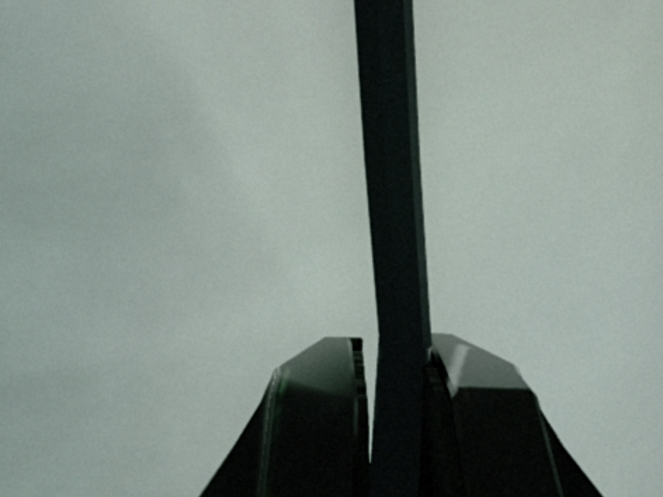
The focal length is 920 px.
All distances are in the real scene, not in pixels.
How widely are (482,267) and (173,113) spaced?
6.7 centimetres

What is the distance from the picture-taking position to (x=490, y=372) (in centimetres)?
8.5

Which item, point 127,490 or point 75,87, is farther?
point 127,490

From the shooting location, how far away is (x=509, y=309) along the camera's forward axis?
0.166 m

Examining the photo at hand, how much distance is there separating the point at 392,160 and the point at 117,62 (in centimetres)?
3.6

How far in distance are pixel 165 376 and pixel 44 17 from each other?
0.163 ft

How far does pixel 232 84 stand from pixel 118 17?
1.7cm

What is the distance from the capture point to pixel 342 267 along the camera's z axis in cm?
13.6

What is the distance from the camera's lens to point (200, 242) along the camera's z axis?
119mm

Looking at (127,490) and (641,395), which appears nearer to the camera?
(127,490)

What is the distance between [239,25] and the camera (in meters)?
0.111

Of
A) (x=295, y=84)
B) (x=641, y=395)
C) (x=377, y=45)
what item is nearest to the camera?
(x=377, y=45)

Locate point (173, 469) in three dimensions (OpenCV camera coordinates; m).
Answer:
(-0.022, 0.031, 0.132)

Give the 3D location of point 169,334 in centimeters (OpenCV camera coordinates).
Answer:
(-2.1, 1.1, 12.2)

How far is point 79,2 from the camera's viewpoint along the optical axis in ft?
0.323

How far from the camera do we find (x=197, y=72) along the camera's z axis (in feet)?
0.360

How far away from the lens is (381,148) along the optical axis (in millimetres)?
87

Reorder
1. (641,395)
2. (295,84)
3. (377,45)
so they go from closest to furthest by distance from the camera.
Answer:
(377,45)
(295,84)
(641,395)

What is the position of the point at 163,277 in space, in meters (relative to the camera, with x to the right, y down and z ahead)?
(-0.021, 0.004, 0.118)

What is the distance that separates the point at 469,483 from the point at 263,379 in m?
0.071

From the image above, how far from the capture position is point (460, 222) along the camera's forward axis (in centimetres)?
14.9
